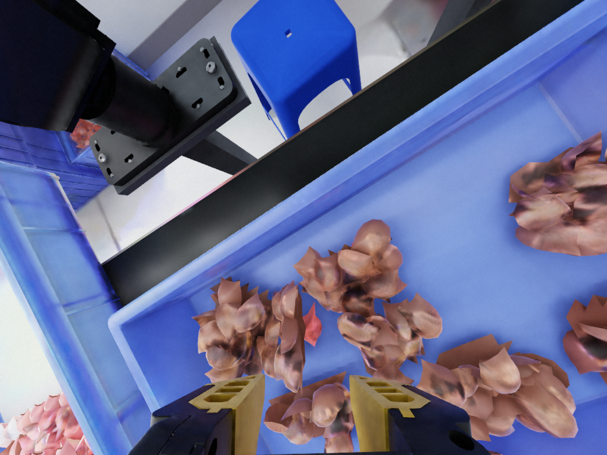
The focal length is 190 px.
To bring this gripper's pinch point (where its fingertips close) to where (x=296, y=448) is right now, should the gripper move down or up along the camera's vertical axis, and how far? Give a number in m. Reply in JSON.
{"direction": "down", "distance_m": 0.149}

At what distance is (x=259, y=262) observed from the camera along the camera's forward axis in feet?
0.699

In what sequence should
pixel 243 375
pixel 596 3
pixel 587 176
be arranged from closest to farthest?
pixel 596 3, pixel 587 176, pixel 243 375

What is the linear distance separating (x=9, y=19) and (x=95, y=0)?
4.462 ft

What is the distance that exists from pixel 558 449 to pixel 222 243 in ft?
0.987

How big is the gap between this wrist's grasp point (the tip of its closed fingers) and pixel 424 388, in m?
0.099

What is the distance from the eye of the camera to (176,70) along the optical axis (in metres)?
0.212

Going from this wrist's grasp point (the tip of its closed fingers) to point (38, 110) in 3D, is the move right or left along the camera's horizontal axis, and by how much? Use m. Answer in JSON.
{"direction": "left", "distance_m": 0.169}

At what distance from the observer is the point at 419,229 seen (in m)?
0.179

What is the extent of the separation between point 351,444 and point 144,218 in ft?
4.779

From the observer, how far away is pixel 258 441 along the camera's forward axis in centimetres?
21.7

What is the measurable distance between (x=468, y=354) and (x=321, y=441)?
179mm

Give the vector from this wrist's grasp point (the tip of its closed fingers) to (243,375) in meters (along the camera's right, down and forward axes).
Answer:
(-0.072, 0.075, 0.107)

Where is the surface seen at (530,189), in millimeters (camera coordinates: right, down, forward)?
(182, -31, 154)

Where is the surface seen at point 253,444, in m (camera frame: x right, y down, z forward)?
(-0.023, 0.100, 0.088)

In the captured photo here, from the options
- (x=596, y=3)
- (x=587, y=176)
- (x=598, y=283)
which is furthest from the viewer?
(x=598, y=283)

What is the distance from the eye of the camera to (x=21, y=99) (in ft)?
0.370

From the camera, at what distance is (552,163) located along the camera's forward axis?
0.493 ft

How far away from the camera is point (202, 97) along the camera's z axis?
0.678ft

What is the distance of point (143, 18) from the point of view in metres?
0.939

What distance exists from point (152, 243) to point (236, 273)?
0.405ft

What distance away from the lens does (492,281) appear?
16.9cm

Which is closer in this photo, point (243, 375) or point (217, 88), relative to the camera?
point (217, 88)

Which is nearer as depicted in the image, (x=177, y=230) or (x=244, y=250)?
(x=244, y=250)

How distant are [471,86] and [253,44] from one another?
0.640 m

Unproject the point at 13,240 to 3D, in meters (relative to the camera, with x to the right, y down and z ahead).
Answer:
(-0.293, 0.014, 0.194)
